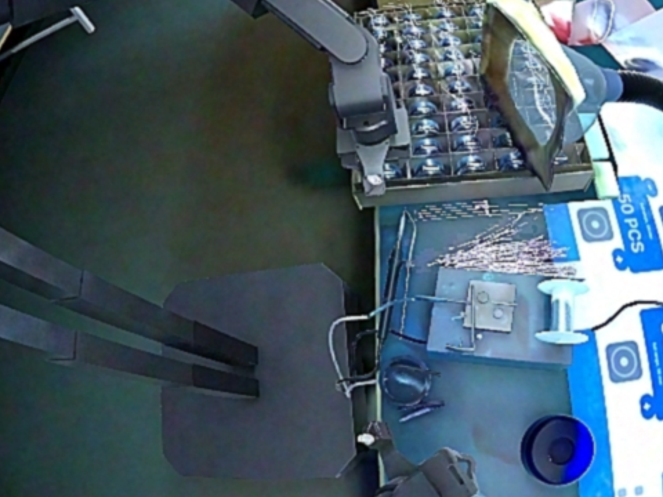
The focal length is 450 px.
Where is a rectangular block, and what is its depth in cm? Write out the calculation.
Location: (536, 318)
Edge pixels: (498, 365), (504, 272)
Size in the image = √((504 − 498)² + (365 − 272)²) = 93 px
Real size ≈ 13.2 cm
Distance from the camera = focal length × real size / size in the image = 450 × 13.2 / 93 = 63.9 cm
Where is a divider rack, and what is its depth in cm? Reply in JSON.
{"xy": [426, 187], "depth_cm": 69.6}
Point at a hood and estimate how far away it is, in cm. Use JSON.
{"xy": [550, 93], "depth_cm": 67.6}
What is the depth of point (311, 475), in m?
1.078
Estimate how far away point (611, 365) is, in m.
0.621
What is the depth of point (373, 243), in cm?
156.2
